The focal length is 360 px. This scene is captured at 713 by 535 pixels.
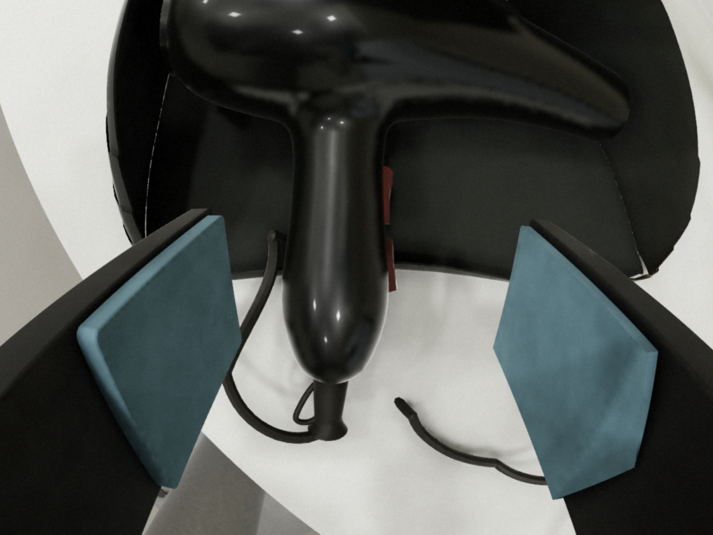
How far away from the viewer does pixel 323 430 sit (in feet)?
0.479

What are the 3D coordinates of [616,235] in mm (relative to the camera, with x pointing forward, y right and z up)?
(185, 163, 21)

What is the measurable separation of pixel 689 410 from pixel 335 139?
0.118 m

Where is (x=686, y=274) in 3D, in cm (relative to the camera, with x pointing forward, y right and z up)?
(19.6, 25.5, -0.5)

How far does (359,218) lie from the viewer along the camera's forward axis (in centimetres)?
12.5

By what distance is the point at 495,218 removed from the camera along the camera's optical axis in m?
0.177

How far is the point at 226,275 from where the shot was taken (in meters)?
0.065

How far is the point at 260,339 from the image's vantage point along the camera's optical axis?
6.73 inches

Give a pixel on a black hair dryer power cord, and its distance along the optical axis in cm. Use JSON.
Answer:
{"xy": [234, 397], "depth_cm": 13.5}

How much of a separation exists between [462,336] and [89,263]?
207 millimetres

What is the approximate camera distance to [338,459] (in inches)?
6.99

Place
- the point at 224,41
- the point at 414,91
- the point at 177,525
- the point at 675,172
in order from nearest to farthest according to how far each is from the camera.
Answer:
the point at 224,41, the point at 414,91, the point at 675,172, the point at 177,525

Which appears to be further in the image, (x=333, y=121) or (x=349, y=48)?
(x=333, y=121)

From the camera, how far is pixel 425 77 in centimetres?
11.0

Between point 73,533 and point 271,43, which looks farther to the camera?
point 271,43

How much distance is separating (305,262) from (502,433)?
15.6 cm

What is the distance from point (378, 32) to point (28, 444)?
0.390 ft

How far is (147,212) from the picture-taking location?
16.2 centimetres
